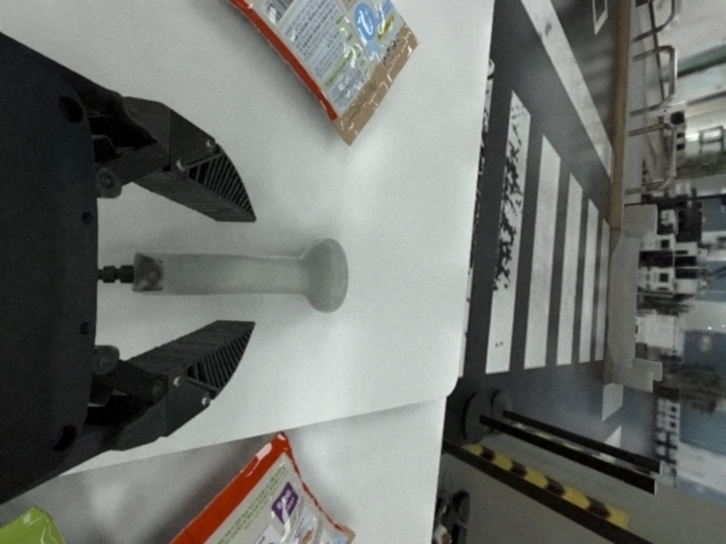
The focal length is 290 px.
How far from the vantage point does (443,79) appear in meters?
0.454

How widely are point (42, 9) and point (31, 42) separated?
0.022 m

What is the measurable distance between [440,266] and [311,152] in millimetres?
259

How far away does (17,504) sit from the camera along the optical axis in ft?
0.658

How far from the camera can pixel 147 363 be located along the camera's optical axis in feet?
0.382

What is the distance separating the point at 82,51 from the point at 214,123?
0.080 m

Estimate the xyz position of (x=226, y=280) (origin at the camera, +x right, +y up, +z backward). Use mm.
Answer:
(-89, -5, -191)

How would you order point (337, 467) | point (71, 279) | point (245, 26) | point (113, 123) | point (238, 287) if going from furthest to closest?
point (337, 467) → point (245, 26) → point (238, 287) → point (113, 123) → point (71, 279)

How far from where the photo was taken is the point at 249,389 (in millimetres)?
261

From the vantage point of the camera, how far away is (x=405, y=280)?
39.8 cm

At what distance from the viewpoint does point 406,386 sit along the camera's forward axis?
40.3 centimetres

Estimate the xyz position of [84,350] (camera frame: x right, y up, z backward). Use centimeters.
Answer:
(-6.3, -1.8, -6.6)

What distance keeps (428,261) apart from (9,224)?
0.413 m

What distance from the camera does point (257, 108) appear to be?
263mm

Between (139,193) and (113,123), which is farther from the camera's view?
(139,193)

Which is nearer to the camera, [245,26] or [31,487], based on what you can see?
[31,487]

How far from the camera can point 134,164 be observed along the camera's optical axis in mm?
93
